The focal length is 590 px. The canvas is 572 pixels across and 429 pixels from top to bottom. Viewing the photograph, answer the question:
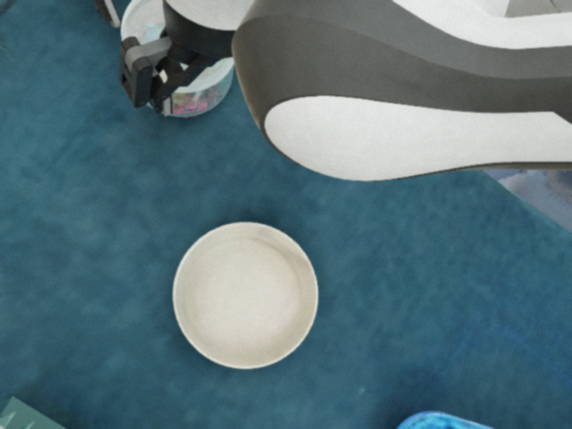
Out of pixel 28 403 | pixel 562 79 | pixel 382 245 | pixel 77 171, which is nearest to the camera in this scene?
pixel 562 79

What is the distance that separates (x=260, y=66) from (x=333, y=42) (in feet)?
0.106

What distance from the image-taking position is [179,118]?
55.7 centimetres

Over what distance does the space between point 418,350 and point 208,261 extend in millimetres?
213

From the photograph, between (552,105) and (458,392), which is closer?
(552,105)

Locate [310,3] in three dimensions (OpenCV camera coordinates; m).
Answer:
(0.008, -0.070, 0.195)

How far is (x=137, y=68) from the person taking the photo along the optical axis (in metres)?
0.389

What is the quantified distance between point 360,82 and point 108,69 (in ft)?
1.380

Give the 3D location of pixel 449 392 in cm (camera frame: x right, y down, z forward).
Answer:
(15.1, 16.5, 54.4)

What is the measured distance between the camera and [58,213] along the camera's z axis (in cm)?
51.7

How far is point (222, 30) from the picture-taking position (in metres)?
0.352

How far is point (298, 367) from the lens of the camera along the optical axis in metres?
0.524

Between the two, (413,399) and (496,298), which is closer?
(413,399)

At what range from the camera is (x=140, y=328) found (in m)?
0.508

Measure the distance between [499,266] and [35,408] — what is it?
0.442 m

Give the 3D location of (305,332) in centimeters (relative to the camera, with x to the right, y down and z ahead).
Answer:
(1.6, 9.6, 47.3)

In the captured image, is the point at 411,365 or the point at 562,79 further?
the point at 411,365

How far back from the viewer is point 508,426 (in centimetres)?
54.6

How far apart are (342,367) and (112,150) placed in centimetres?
28.9

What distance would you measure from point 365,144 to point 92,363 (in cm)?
37.4

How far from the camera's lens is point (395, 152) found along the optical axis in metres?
0.213

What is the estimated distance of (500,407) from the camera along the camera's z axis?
549 millimetres

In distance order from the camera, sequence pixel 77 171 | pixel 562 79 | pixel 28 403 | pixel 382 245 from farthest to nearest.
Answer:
pixel 382 245, pixel 77 171, pixel 28 403, pixel 562 79
